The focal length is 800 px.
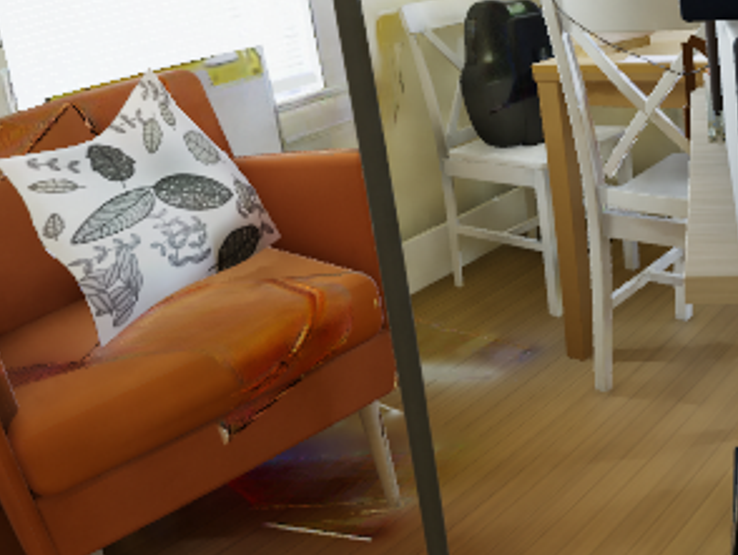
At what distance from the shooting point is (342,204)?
136.8 cm

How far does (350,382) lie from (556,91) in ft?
2.687

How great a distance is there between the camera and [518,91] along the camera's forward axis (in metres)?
2.161

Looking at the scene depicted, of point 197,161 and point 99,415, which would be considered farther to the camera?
point 197,161

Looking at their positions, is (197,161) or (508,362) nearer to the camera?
(197,161)

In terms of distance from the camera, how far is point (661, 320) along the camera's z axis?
2.060m

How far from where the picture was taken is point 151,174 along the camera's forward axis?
128.8 centimetres

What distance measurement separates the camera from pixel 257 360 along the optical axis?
3.967 ft

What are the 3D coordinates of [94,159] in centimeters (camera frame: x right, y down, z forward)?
(-44.9, -19.3, 124.0)

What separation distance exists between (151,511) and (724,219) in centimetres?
92.4

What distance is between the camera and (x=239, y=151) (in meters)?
1.960

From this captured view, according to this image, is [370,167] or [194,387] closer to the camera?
[370,167]

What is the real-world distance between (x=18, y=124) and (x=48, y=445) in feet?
2.287

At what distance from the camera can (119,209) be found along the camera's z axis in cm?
122.7

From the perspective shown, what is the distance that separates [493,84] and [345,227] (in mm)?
949

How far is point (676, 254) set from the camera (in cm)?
194.0

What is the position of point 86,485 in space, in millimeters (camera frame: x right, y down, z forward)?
(-411, 305, 1087)

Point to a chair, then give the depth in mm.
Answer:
[578,3], 1398 mm
